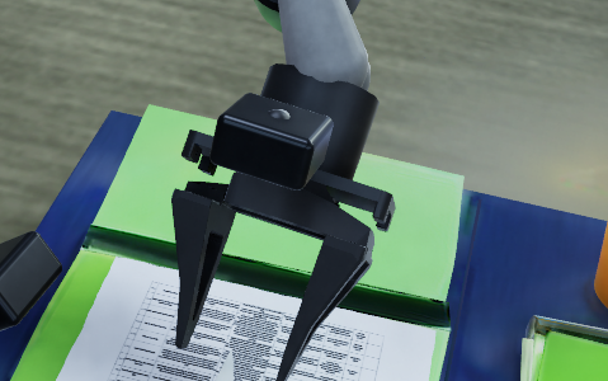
Under 200 cm from the camera, the spot at <498, 313>?
=> Yes.
What's the length of the vector from the spot at <498, 313> to the spot at <469, 281> in centimetres? Leave out the unit.
=> 4.9
How far do you reckon the spot at <491, 332> is from the spot at <599, 243> in centimetres? Leave out the unit.
=> 19.8
Camera distance of the spot at <599, 243> in centimetres? Leave out the unit.
=> 126.7
Find the real distance, not the image one, between the spot at <164, 248> and the spot at <67, 234>. Report lengths in centimetres. Leave out the unit.
=> 10.2
Could you estimate how far the spot at <491, 332> is from the camera in centimetres? Leave out the unit.
=> 114.7
